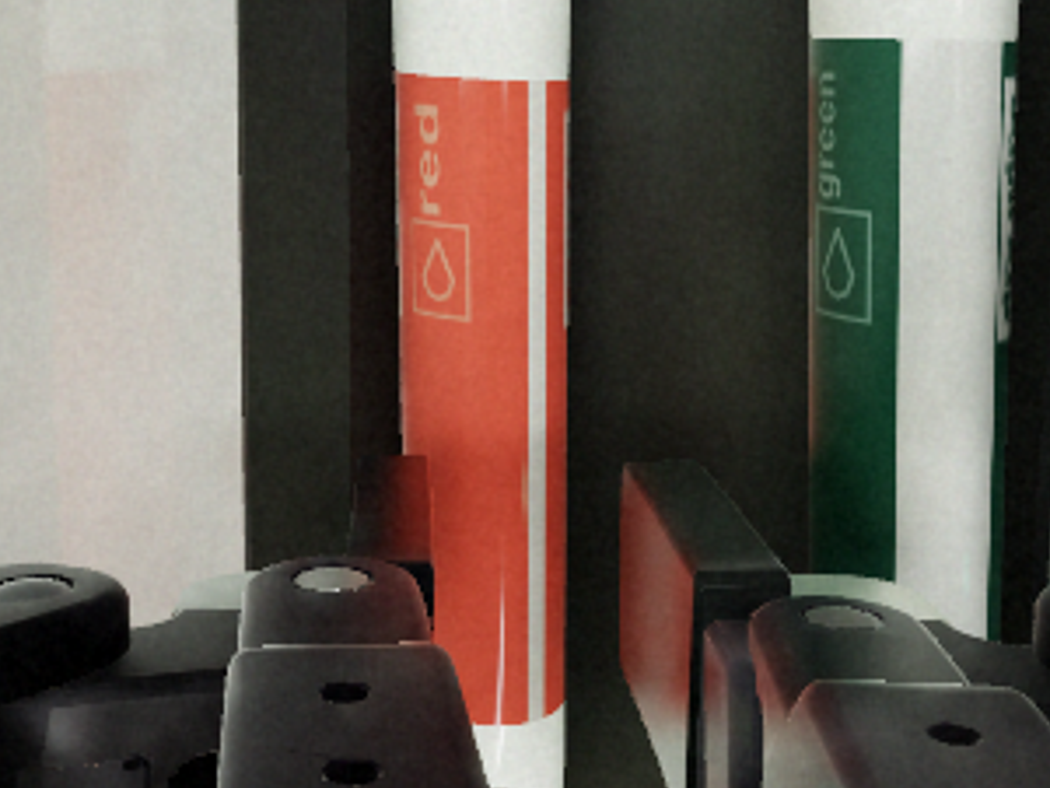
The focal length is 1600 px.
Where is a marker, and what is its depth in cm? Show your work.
Location: (887, 260)
Endpoints: (809, 232), (1011, 232)
Span in pixels = 1011 - 809 = 202 px
Actual span ~ 1.6 cm
Depth = focal length * actual span / span in pixels = 1600 * 1.6 / 202 = 12.7 cm
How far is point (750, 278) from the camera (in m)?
0.157
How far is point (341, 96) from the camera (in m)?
0.160
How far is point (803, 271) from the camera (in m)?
0.154
